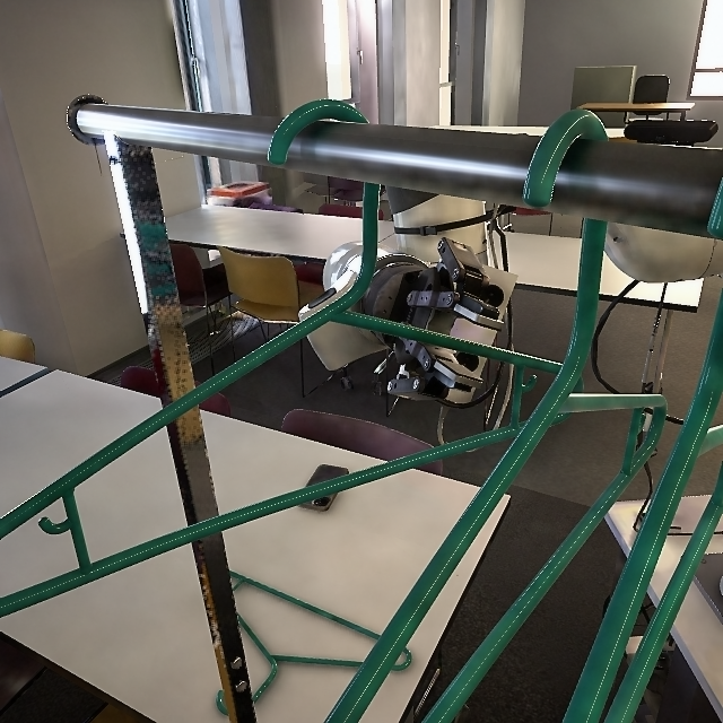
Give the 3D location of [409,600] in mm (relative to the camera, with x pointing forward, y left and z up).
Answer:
(206, -16, -78)

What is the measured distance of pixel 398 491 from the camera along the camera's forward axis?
1413 millimetres

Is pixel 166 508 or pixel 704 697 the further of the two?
pixel 166 508

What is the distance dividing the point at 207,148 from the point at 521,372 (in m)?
0.25

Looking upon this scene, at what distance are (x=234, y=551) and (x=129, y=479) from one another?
38.9cm

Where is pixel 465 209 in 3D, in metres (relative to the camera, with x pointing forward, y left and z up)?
(0.626, -0.104, 0.151)

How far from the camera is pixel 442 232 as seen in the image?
628 millimetres

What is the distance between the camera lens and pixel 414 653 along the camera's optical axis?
1.04 meters

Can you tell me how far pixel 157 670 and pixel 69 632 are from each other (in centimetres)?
19.7

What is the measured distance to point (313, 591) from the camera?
1164 mm

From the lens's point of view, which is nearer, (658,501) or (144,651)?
(658,501)

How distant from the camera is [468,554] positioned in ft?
4.04

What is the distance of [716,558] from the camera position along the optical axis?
3.788ft

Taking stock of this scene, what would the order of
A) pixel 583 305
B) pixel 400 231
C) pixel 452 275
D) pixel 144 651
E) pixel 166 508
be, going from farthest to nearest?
pixel 166 508, pixel 144 651, pixel 400 231, pixel 452 275, pixel 583 305

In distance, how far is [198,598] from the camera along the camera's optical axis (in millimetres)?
1160

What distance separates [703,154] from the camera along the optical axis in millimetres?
182

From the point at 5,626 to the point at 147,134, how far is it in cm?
106.1
